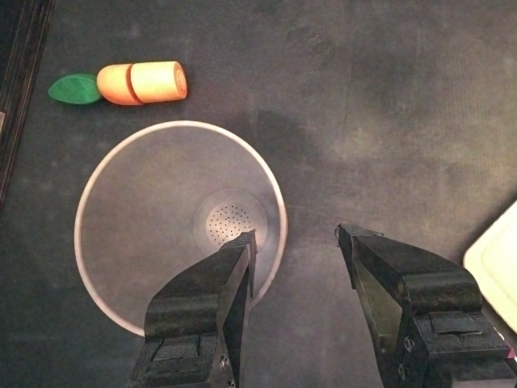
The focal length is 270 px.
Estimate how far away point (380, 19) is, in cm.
27.6
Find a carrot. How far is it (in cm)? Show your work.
Position in the image: (125, 78)
Opposite edges: (48, 90), (185, 80)
Size in the image = sqrt((185 - 48)^2 + (90 - 80)^2) = 137 px
True size ≈ 13.4 cm
Distance = focal length * true size / size in the image = 270 * 13.4 / 137 = 26.4 cm
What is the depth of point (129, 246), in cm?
19.6
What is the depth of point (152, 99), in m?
0.27
